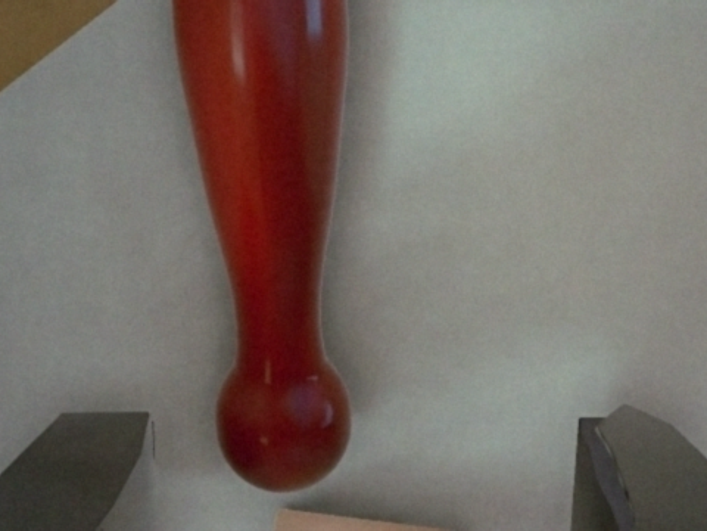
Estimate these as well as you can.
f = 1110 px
How far is the dark red bowling pin seen at (261,220) from me, looking through this camera? Use a full sentence.
The camera sees the dark red bowling pin seen at (261,220) at a depth of 12.2 cm.
What's the camera depth reading for pixel (666,527)? Use a full sentence.
From the lens, pixel (666,527) is about 10.9 cm away.
How far does pixel (289,25) lie from the point of view of this shot? Use a full sentence.
From the lens, pixel (289,25) is about 11.1 cm away.
How far is pixel (295,339) from where the picture was taken? Use a full sentence.
The picture puts pixel (295,339) at a depth of 13.1 cm.
Where along the depth axis is pixel (105,481), counting from the camera? Use a full sentence.
Measured from the camera, pixel (105,481) is 12.1 cm away.
If I drew a straight line from the dark red bowling pin seen at (261,220) to pixel (37,22), how long would it be? Use a full sentence.
Pixel (37,22) lies at a distance from the dark red bowling pin seen at (261,220) of about 3.7 cm.
How far does pixel (240,332) lie from the point of view of this shot? Use a full sentence.
The picture puts pixel (240,332) at a depth of 13.3 cm.
